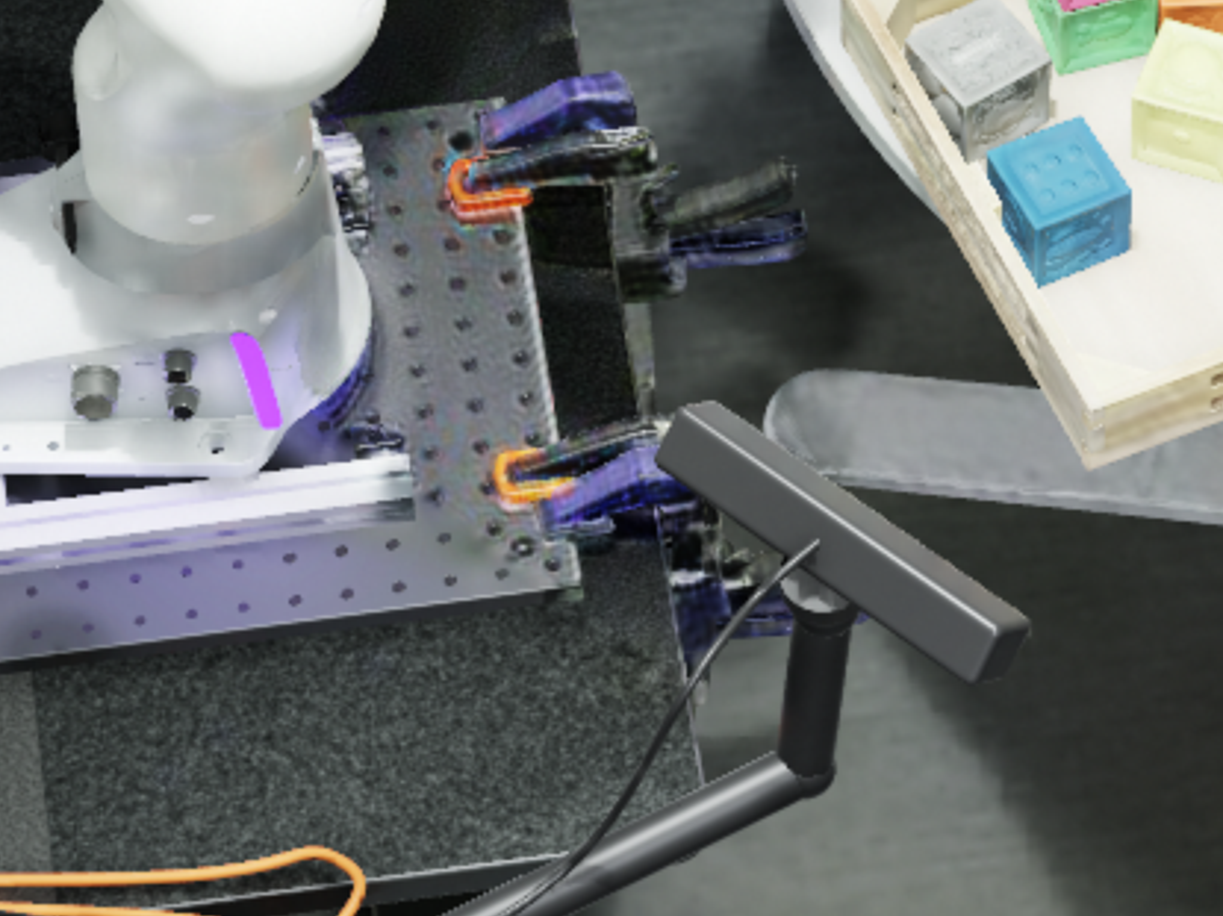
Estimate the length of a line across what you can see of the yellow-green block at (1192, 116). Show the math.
Actual size ≈ 7.2 cm
Opposite edges: (1177, 170), (1216, 32)
Size in the image = √((1216 - 1177)² + (170 - 32)²) = 143 px
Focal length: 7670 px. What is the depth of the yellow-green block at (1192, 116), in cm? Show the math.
Depth = focal length × actual size / size in the image = 7670 × 7.2 / 143 = 386.2 cm
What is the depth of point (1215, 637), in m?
4.599
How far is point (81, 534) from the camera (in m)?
3.717
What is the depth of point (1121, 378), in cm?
375.4
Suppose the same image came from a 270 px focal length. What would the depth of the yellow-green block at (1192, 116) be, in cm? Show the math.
Depth = focal length × actual size / size in the image = 270 × 7.2 / 143 = 13.6 cm
